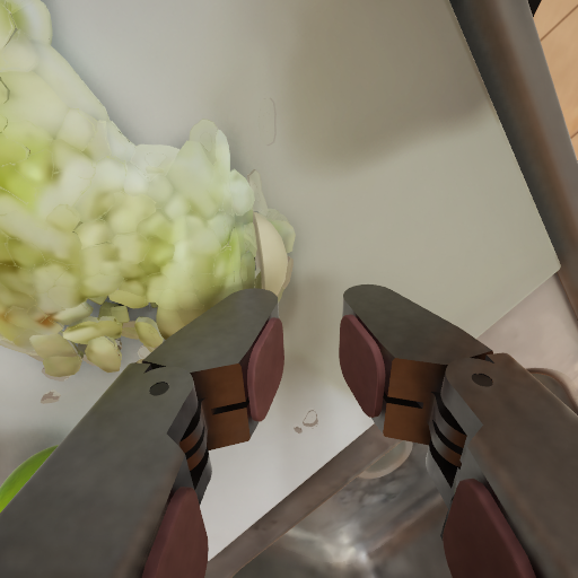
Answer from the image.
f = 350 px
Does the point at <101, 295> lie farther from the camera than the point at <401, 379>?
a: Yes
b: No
a
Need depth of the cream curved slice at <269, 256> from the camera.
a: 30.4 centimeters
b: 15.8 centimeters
b
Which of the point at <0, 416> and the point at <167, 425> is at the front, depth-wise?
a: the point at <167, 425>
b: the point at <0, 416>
a
